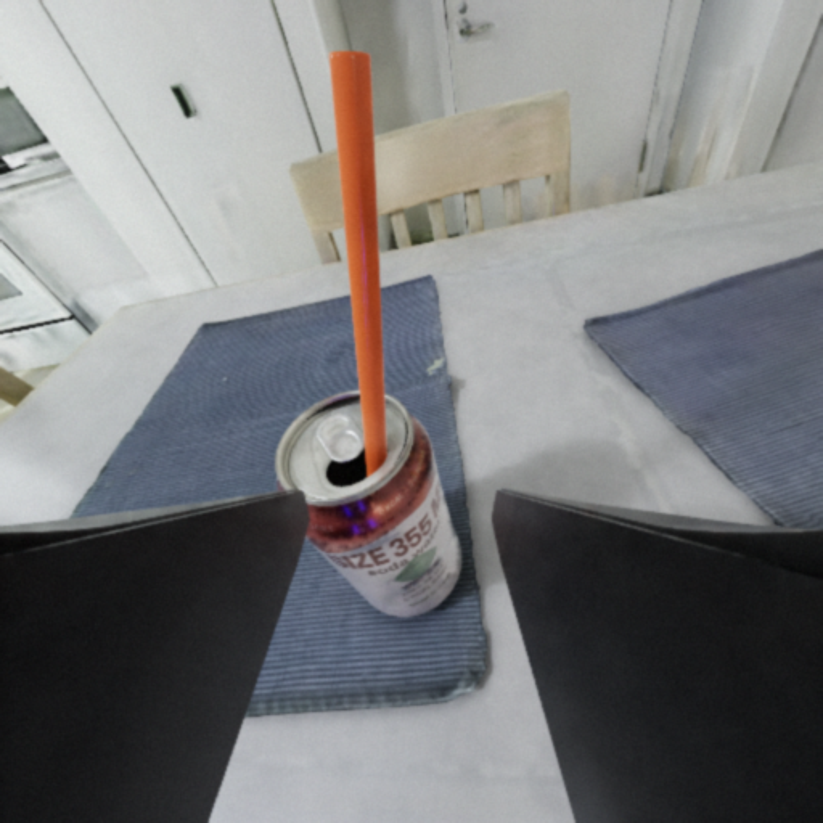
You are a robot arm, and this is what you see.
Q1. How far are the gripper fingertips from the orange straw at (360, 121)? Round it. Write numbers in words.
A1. nine centimetres

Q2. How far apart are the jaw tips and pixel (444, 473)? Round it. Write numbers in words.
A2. seventeen centimetres

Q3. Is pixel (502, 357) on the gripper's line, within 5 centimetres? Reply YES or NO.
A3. NO

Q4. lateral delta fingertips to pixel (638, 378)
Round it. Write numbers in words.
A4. eighteen centimetres to the right

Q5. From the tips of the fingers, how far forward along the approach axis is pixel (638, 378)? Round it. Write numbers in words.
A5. nineteen centimetres

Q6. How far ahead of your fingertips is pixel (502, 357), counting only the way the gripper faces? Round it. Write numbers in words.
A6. twenty-five centimetres

